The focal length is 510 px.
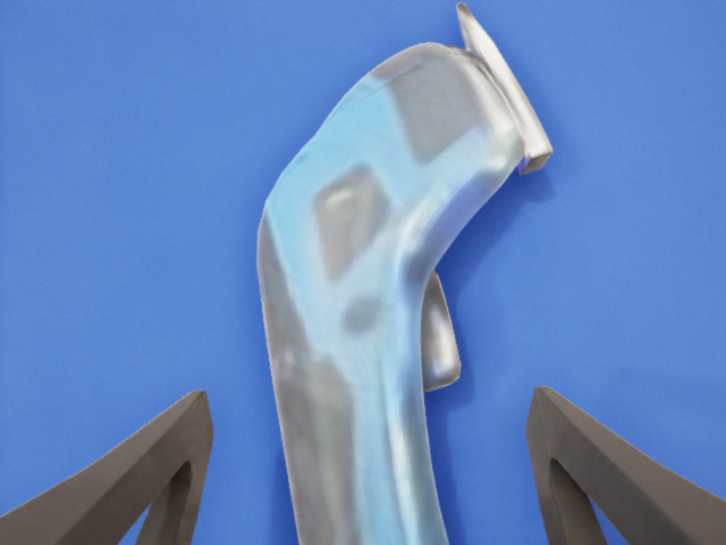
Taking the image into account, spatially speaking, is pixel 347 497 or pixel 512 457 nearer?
pixel 347 497

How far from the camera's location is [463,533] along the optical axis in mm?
144

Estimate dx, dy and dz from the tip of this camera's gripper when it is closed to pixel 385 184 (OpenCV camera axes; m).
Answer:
(0.005, -0.054, 0.020)

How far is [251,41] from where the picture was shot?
19.3cm

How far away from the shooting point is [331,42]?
19.3 cm

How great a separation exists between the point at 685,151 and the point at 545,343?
0.088m

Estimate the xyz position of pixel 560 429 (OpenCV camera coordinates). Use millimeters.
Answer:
(37, 29, 95)

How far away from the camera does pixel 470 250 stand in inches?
6.63

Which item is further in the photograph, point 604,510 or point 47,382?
point 47,382

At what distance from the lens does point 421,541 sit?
0.375 ft

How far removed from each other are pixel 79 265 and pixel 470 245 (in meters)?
0.129

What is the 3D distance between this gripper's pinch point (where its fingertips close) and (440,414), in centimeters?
4.6

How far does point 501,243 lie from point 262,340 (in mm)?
84

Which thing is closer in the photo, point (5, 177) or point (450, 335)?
point (450, 335)

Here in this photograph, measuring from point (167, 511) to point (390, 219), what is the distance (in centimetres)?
8.2

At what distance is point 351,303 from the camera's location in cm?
12.7

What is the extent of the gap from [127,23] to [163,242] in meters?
0.093

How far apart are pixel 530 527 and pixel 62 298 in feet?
0.521

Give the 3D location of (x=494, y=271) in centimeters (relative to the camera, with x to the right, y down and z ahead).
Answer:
(4.3, 0.0, 16.6)

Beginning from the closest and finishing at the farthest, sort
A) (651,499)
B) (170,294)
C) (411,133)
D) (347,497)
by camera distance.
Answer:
(651,499) < (347,497) < (411,133) < (170,294)

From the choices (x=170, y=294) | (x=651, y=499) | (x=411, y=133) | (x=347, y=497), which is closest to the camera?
(x=651, y=499)

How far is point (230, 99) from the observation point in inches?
7.30

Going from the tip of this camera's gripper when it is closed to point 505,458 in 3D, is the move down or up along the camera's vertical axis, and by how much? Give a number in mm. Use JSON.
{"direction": "down", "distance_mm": 23}

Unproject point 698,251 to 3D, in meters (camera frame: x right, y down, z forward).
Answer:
(0.110, -0.007, 0.168)

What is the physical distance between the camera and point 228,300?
0.164 metres

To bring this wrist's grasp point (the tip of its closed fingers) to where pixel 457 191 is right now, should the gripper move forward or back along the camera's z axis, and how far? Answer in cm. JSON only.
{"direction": "forward", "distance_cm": 2.4}

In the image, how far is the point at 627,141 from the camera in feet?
0.590
